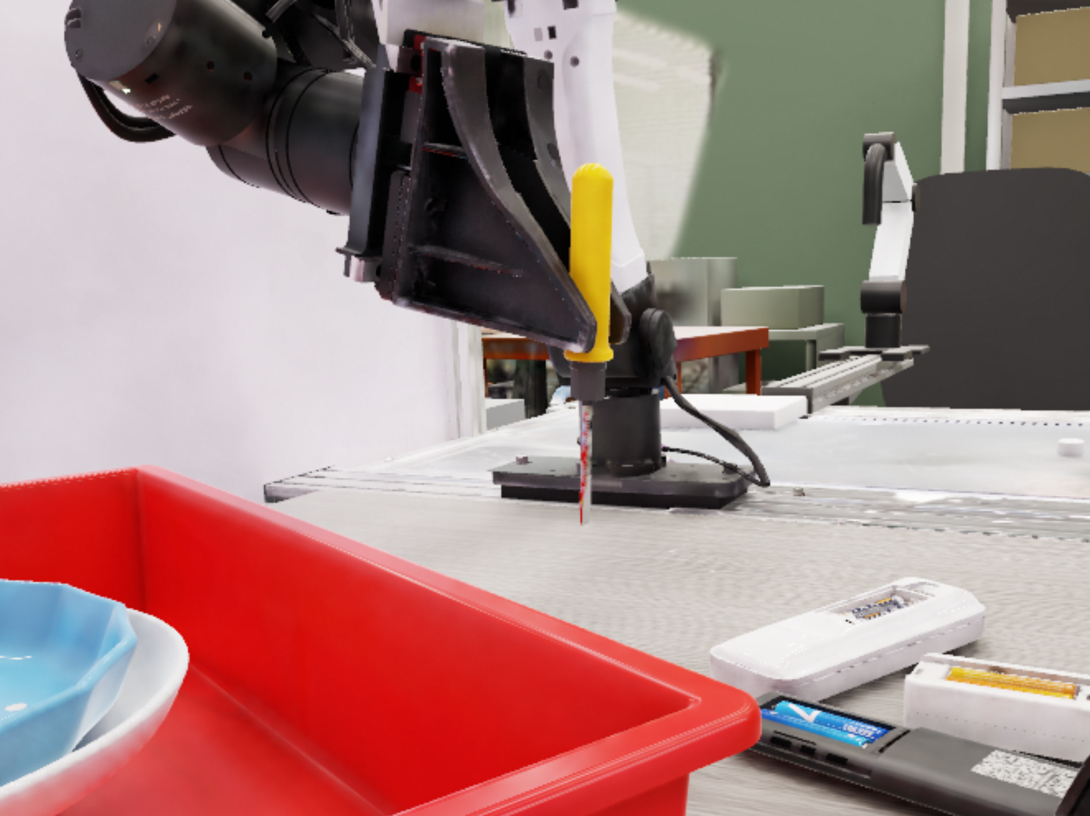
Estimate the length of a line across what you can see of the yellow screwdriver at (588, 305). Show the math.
Actual size ≈ 14.1 cm
Edges: (588, 163), (588, 524)
Apparent size = 524 − 163 = 361 px
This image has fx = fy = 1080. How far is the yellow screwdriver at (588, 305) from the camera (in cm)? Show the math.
Depth = focal length × actual size ÷ apparent size = 1080 × 14.1 ÷ 361 = 42.2 cm
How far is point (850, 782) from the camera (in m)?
0.36
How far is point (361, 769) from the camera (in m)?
0.36
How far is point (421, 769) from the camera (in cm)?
32.3
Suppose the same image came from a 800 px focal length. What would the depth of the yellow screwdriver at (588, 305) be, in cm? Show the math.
Depth = focal length × actual size ÷ apparent size = 800 × 14.1 ÷ 361 = 31.2 cm
